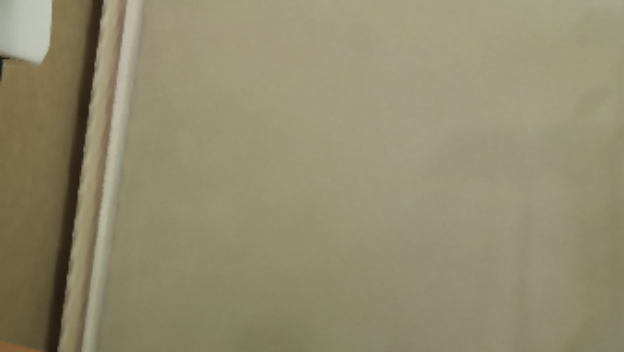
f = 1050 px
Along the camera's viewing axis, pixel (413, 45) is 1.19 m out.
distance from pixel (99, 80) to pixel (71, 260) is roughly 0.24 m
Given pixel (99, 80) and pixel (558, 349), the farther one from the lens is pixel (99, 80).
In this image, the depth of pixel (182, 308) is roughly 1.28 m.
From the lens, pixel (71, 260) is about 1.34 m away.
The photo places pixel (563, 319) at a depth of 1.11 m.
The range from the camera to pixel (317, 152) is 1.23 m.
